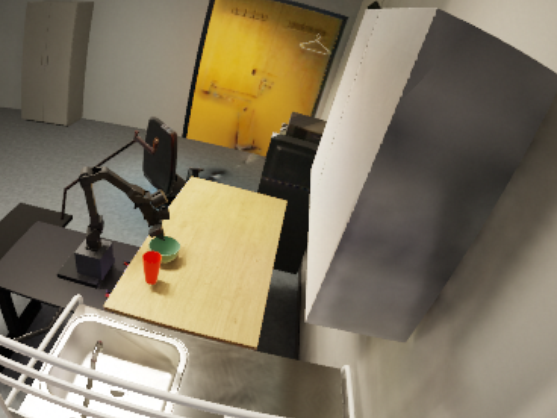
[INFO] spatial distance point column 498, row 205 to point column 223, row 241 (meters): 1.423
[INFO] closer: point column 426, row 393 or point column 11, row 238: point column 426, row 393
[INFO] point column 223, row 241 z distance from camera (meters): 1.930
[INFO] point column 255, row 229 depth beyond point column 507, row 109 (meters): 1.472
